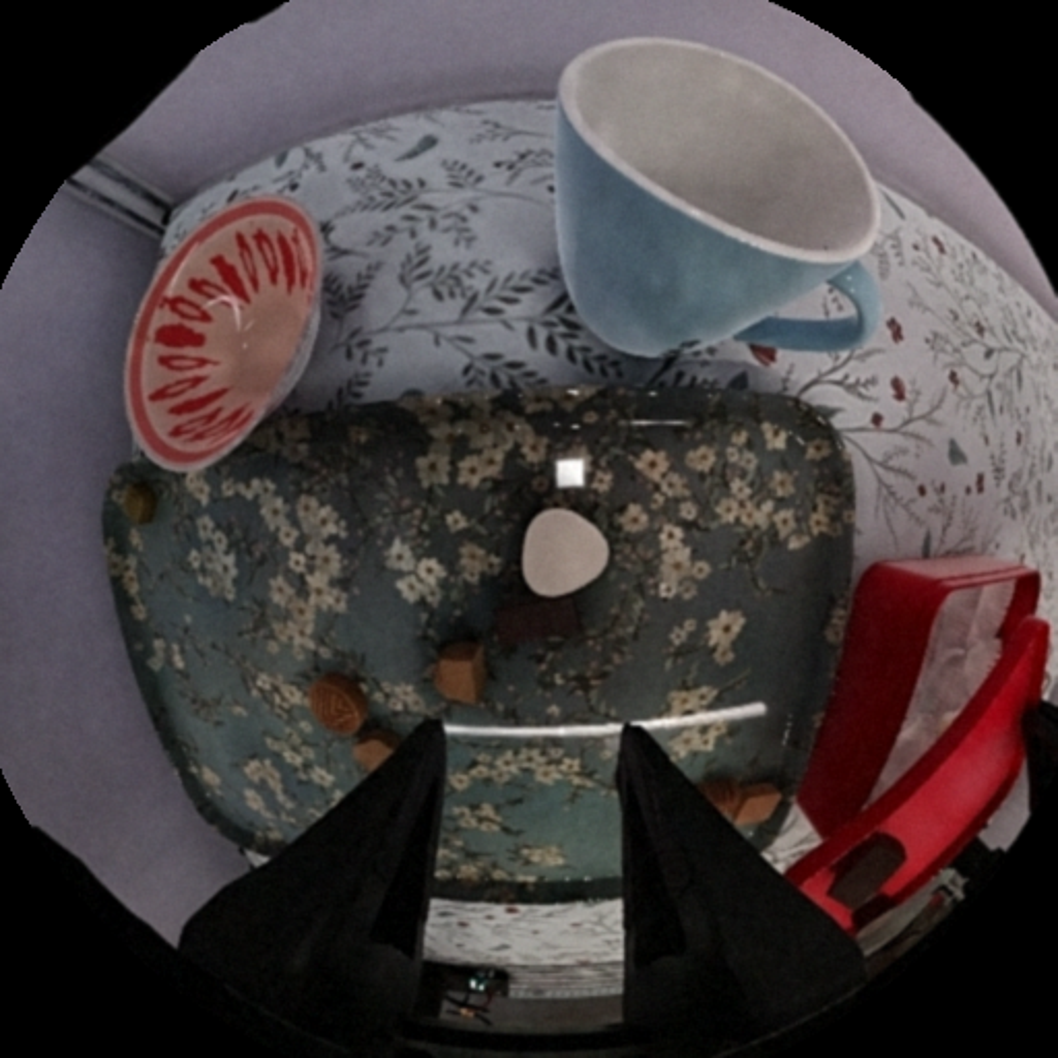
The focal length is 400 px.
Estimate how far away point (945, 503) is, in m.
0.162
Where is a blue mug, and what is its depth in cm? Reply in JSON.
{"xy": [660, 267], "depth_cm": 7.2}
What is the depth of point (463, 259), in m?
0.158
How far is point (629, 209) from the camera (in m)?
0.059
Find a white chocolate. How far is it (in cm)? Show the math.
Position in the image: (556, 546)
Edges: (528, 584), (589, 522)
Span in pixels = √((589 - 528)² + (584 - 522)²) = 87 px
Actual span ≈ 3.3 cm
Depth = focal length × actual span / span in pixels = 400 × 3.3 / 87 = 15.2 cm
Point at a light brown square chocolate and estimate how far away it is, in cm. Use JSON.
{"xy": [461, 670], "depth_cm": 15.4}
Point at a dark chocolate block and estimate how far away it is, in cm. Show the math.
Position in the image: (548, 612)
Edges: (496, 624), (578, 607)
Span in pixels = √((578 - 496)² + (624 - 607)²) = 84 px
Actual span ≈ 3.2 cm
Depth = focal length × actual span / span in pixels = 400 × 3.2 / 84 = 15.2 cm
